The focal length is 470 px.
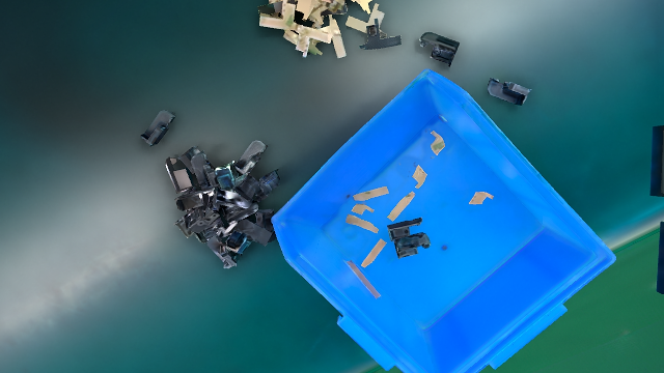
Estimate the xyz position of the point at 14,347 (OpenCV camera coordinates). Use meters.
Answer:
(-0.222, 0.113, 0.331)

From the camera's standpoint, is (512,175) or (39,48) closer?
(512,175)

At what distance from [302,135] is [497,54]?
0.127 m

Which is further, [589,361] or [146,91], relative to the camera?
[589,361]

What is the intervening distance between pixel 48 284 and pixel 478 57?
0.317 meters

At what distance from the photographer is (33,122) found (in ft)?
0.974

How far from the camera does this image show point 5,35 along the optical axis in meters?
0.286

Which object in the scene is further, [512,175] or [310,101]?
[310,101]

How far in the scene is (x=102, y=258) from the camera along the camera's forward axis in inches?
12.41

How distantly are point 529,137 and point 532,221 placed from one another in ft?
0.173

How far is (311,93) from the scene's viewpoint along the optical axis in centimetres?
29.0

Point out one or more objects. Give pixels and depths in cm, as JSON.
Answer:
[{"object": "dark grey component", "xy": [507, 91], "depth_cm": 28.6}, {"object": "blue bin", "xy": [465, 300], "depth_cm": 30.2}]

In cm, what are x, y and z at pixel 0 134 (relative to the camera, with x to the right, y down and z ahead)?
(-21.0, -3.3, 29.9)

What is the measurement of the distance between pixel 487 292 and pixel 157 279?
8.45 inches

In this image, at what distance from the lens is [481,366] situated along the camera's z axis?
0.817 feet

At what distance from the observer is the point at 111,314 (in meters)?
0.324

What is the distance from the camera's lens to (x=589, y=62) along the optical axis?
11.14 inches

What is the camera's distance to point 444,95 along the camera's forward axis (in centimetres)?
24.3
